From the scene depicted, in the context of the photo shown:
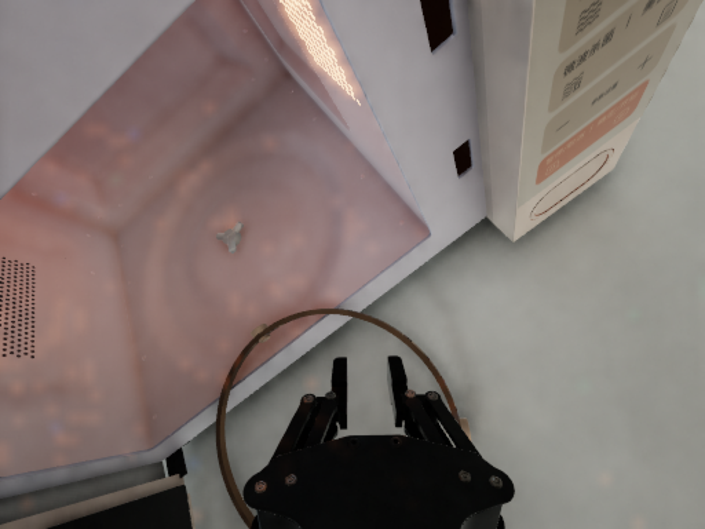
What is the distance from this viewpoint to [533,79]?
4.27 inches

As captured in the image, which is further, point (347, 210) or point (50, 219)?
point (50, 219)

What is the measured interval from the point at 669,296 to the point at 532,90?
0.585 feet

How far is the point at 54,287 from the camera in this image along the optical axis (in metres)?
0.296

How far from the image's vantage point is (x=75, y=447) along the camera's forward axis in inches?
8.80

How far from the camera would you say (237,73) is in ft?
1.100

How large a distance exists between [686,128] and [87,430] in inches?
18.91

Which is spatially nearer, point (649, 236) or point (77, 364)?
point (649, 236)

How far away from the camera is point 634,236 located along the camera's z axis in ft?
0.708

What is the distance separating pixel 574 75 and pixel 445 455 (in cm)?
15.1

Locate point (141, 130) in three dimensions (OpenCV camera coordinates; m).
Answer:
(-0.226, -0.143, 0.342)

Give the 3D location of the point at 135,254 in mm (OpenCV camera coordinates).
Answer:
(-245, -12, 362)

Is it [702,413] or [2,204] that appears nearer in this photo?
[702,413]

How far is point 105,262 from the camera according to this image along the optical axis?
1.158ft

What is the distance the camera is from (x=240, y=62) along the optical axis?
1.085 feet

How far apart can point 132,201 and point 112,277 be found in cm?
9.3

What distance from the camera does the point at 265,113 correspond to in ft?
1.139
